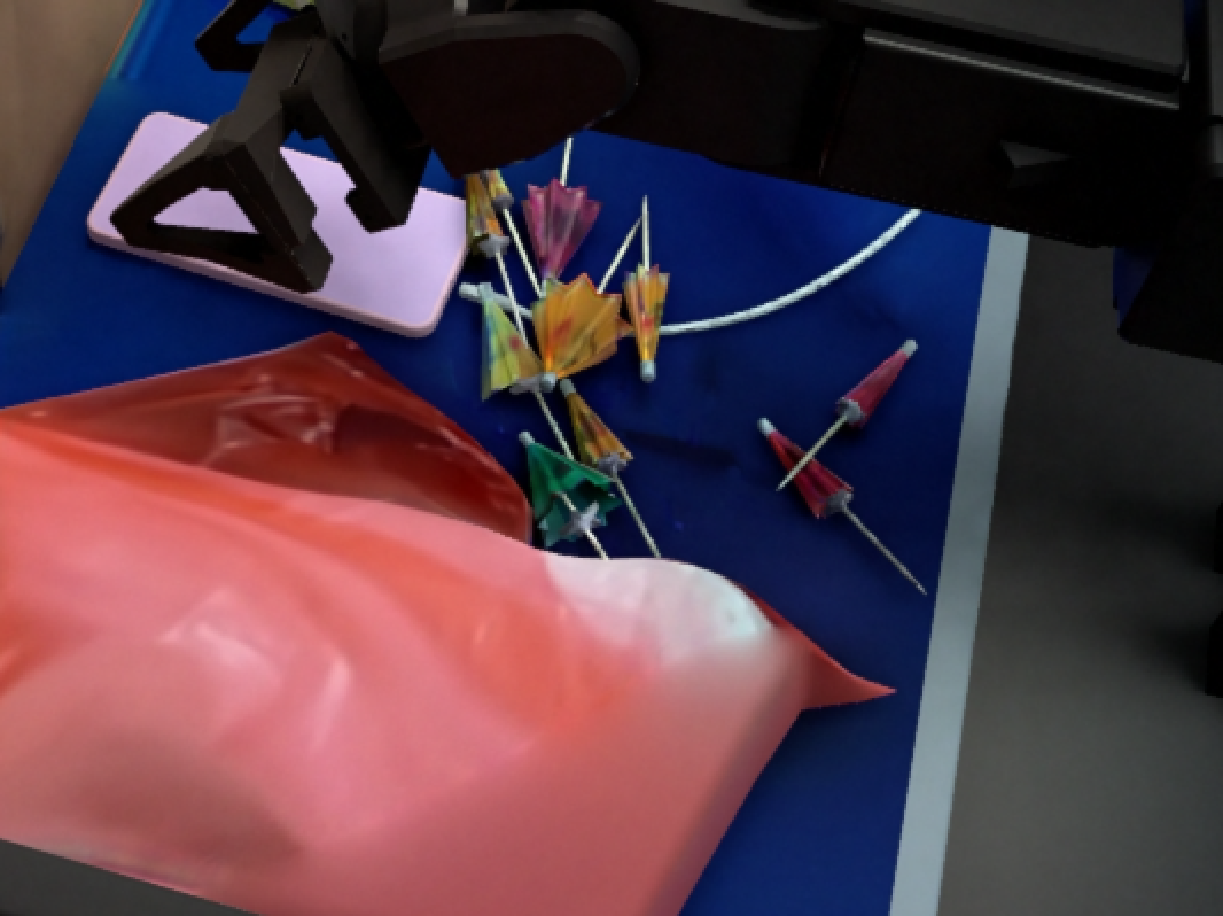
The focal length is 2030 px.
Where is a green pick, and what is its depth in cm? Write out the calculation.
Location: (581, 494)
Edges: (532, 502), (614, 486)
Span in pixels = √((614 - 532)² + (502 - 486)²) = 84 px
Actual span ≈ 3.2 cm
Depth = focal length × actual span / span in pixels = 2030 × 3.2 / 84 = 77.3 cm
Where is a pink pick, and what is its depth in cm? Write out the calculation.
Location: (572, 221)
Edges: (529, 199), (585, 237)
Span in pixels = √((585 - 529)² + (237 - 199)²) = 68 px
Actual span ≈ 2.9 cm
Depth = focal length × actual span / span in pixels = 2030 × 2.9 / 68 = 86.6 cm
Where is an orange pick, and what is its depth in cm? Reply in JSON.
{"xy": [577, 336], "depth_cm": 81.7}
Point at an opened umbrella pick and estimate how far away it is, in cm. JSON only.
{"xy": [519, 368], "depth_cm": 82.4}
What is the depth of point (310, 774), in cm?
66.4
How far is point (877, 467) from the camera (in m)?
0.822
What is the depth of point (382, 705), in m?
0.677
